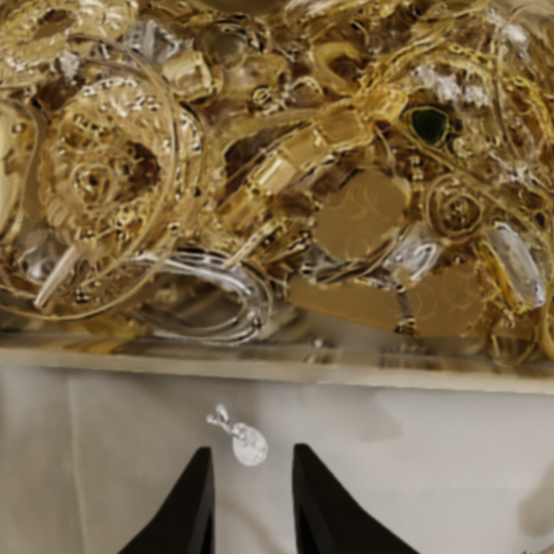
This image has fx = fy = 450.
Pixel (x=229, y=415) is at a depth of 12.1 centimeters.
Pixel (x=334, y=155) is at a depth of 10.3 centimeters.
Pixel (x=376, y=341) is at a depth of 12.0 centimeters.
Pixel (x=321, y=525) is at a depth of 6.8 centimeters.
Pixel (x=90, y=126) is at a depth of 9.5 centimeters.
